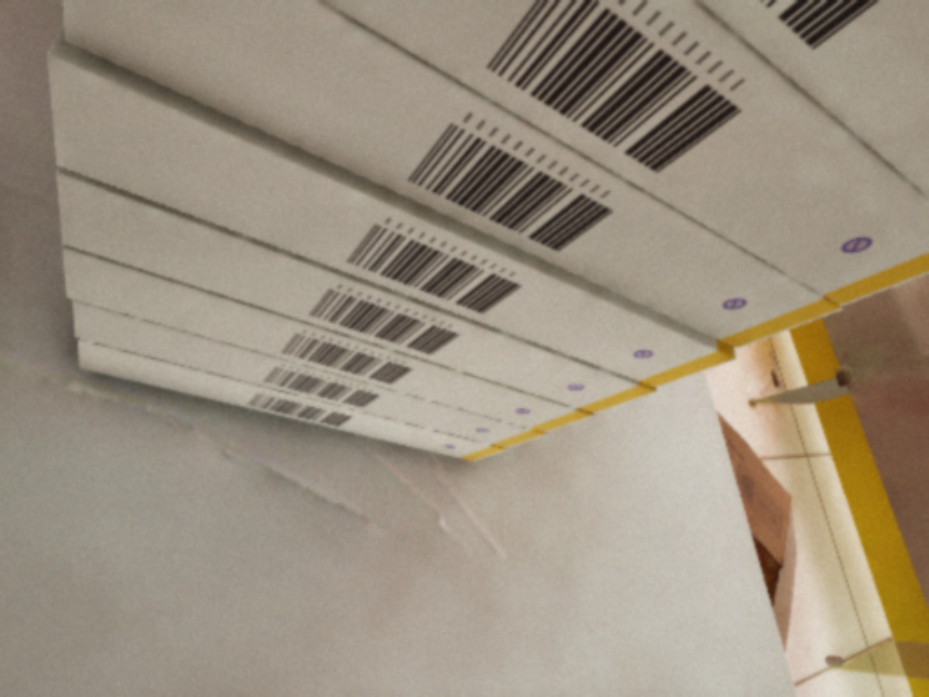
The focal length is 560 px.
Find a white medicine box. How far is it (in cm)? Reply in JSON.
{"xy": [254, 282], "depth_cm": 10.5}
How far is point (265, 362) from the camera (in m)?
0.14
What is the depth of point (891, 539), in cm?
139.1
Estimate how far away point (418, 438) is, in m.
0.18
